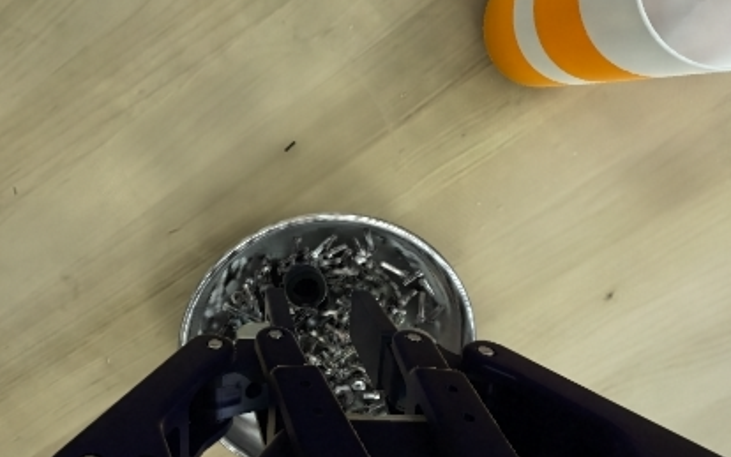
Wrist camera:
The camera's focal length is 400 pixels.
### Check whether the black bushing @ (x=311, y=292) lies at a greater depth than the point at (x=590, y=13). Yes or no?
yes

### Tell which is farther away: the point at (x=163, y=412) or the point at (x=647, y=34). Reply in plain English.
The point at (x=647, y=34) is further away.

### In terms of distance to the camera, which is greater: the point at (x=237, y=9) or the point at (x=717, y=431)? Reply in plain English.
I think the point at (x=717, y=431).

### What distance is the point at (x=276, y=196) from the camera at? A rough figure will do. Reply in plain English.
Roughly 21 centimetres.

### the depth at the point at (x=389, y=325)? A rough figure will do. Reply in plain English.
Around 14 centimetres.

